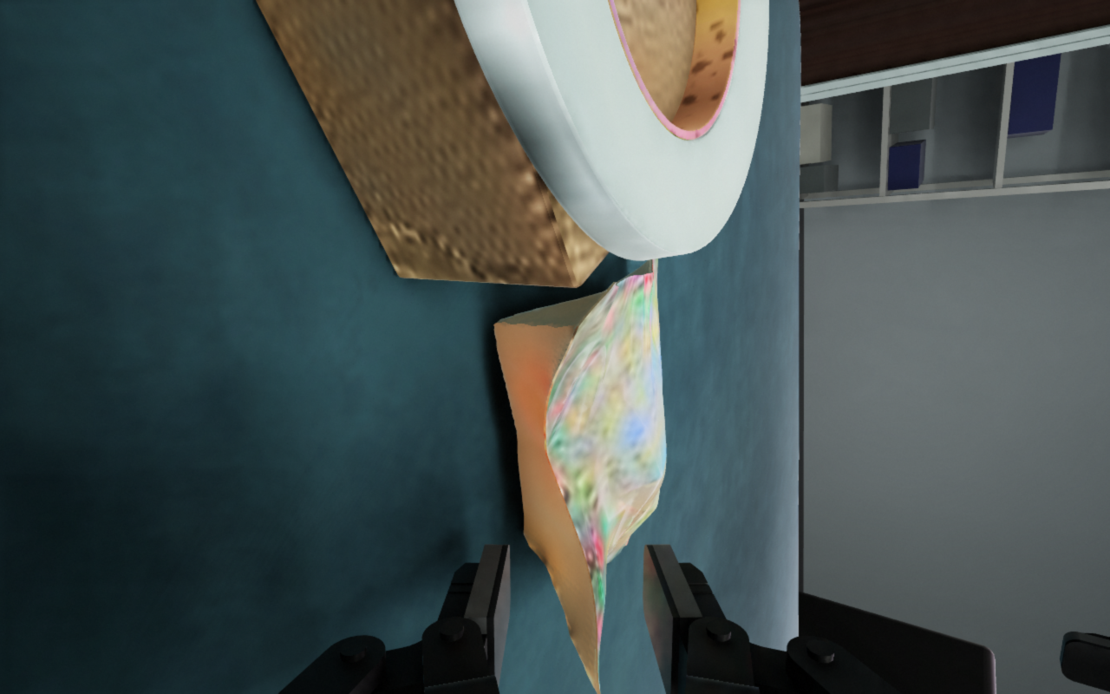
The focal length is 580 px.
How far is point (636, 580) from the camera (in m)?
0.283
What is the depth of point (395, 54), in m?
0.103
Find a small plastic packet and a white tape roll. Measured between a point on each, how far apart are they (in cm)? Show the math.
Small plastic packet: pixel (571, 434), depth ≈ 17.4 cm
White tape roll: pixel (659, 180), depth ≈ 11.3 cm
Gap across the image ≈ 6.1 cm
Depth gap = 17.4 - 11.3 = 6.1 cm
Distance = sqrt(gap across the image^2 + depth gap^2) = sqrt(6.1^2 + 6.1^2) = 8.6 cm
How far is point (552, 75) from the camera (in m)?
0.083
